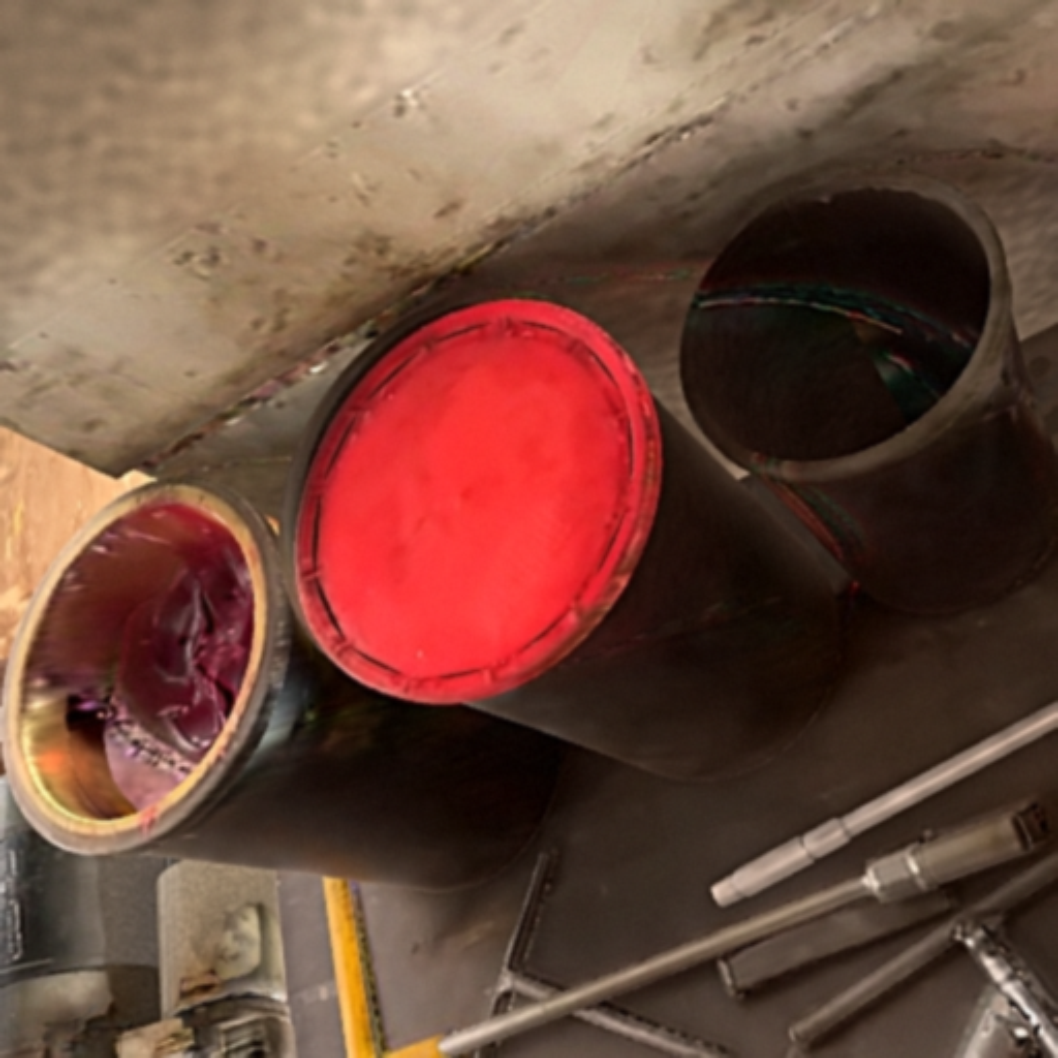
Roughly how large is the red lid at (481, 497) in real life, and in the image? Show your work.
Actual span ≈ 10.3 cm
Edge pixels: (384, 692), (574, 312)
Span in the image = √((574 − 384)² + (692 − 312)²) = 425 px
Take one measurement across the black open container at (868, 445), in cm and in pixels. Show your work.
Actual span ≈ 8.4 cm
Edge pixels: (707, 440), (1024, 360)
Span in the image = √((1024 − 707)² + (440 − 360)²) = 327 px
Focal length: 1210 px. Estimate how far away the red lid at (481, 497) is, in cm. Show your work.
Distance = focal length × actual span / span in the image = 1210 × 10.3 / 425 = 29.3 cm
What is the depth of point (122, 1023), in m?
0.44
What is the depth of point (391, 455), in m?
0.32
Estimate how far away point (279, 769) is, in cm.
33.1
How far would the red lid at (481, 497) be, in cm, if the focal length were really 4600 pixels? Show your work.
Distance = focal length × actual span / span in the image = 4600 × 10.3 / 425 = 111.5 cm
